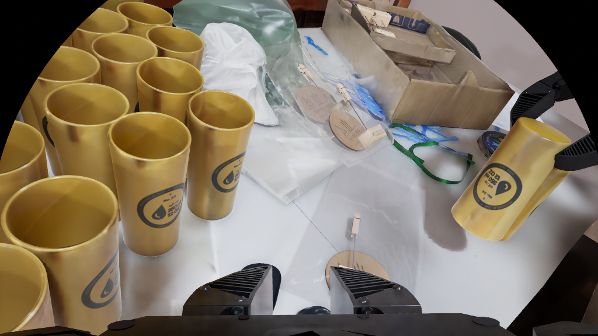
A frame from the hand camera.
- closer to the fingers: pixel (178, 94) or the gold cup near (218, 146)
- The gold cup near (218, 146).
- how much up/down does the arm need to go, in the gripper's frame, to face pixel (171, 166) straight on
Give it in mm.
- 66 millimeters up.
- Relative to the hand, does pixel (34, 137) fall on the left or right?
- Left.
- gripper to pixel (171, 166): go left or go right?
- Left.
- how far is pixel (171, 166) in front of gripper along the direction its pointing
Give it in mm.
- Roughly 136 millimeters.
